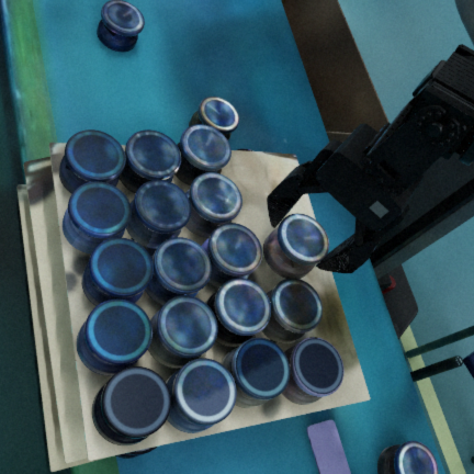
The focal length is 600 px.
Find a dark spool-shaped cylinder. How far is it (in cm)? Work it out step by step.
Pixel: (139, 404)
Endpoints: (102, 436), (161, 377)
Size in pixels = √((161 - 102)² + (436 - 377)²) = 83 px
Physical size ≈ 7.2 cm
Depth = focal length · physical size / size in pixels = 600 · 7.2 / 83 = 52.0 cm
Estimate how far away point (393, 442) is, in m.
0.779
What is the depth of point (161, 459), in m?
0.644
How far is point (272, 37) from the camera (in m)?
1.033
